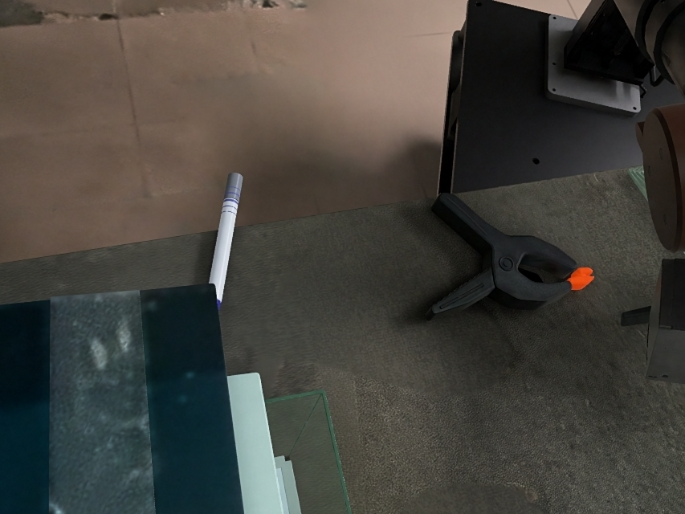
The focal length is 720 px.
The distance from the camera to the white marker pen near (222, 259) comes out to 0.597 m.
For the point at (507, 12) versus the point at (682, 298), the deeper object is the point at (507, 12).
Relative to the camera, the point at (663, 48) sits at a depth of 0.349 m.
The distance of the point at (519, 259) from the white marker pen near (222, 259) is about 0.260 m.
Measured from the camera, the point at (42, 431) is 0.337 m away.
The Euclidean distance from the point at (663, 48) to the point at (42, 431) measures 0.349 m.
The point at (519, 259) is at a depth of 0.635 m.
